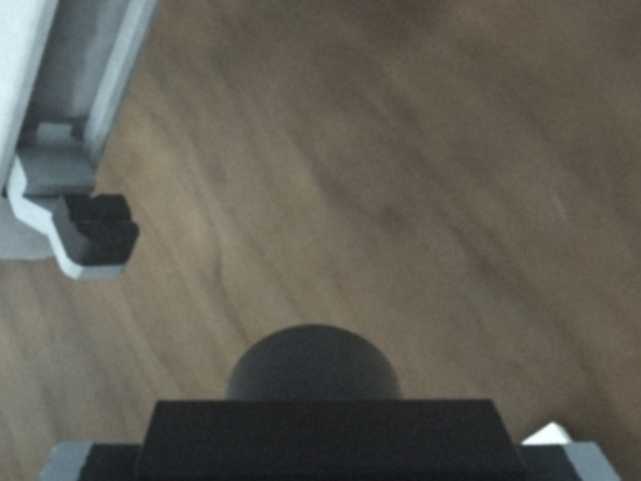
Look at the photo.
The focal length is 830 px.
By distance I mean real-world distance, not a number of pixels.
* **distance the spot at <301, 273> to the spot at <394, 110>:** 8.9 cm
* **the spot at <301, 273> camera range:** 39.1 cm
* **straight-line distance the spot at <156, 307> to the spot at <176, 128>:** 10.0 cm
